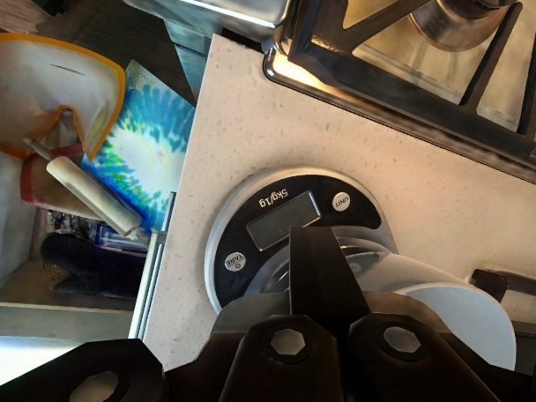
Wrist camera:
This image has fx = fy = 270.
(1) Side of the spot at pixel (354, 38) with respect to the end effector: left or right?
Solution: right
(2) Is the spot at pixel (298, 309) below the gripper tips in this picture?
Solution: yes
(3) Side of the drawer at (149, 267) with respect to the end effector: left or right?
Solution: left
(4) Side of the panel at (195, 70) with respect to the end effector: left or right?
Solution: left
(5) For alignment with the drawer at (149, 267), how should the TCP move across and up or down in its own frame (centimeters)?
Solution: left: 14.4 cm / down: 10.0 cm
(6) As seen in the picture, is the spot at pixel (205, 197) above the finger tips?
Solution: yes
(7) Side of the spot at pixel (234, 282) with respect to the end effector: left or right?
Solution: left
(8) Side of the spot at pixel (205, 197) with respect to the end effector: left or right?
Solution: left
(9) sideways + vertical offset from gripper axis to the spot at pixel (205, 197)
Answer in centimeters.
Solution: left: 6.6 cm / down: 1.3 cm
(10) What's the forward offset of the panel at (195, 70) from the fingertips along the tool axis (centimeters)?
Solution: about 30.6 cm
